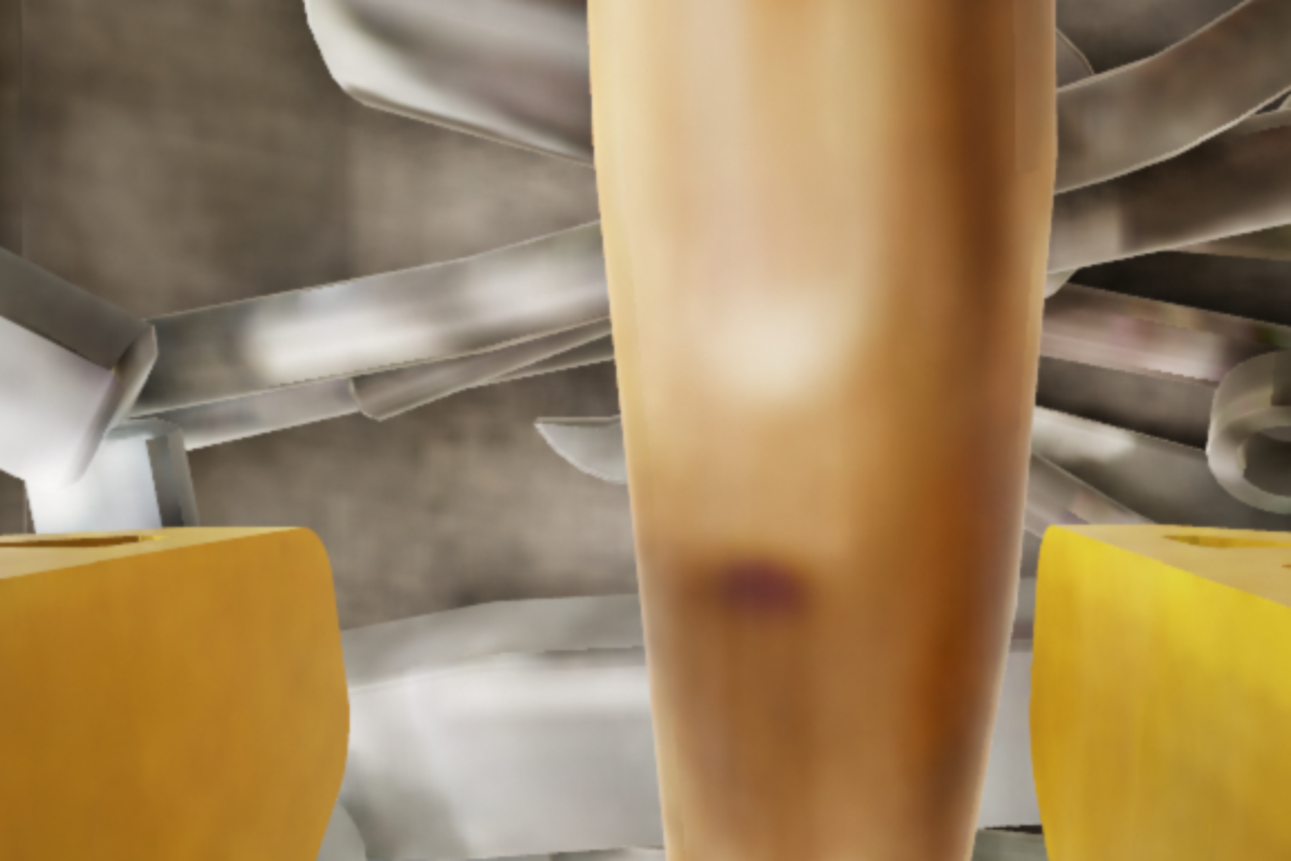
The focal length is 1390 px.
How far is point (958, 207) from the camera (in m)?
0.064
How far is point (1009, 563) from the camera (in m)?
0.076
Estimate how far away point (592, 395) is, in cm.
12.6
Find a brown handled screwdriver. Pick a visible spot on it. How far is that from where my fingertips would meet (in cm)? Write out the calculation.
Where the fingertips would meet: pixel (675, 628), depth ≈ 7.4 cm
Brown handled screwdriver: pixel (816, 539), depth ≈ 6.8 cm
Ahead = object depth − fingertip depth = 6.8 − 7.4 = -0.6 cm
Right of the fingertips ≈ 0.8 cm
Down from the fingertips ≈ -0.5 cm
Straight-line distance = √(ahead² + right² + down²) = √((-0.6)² + 0.8² + (-0.5)²) = 1.1 cm
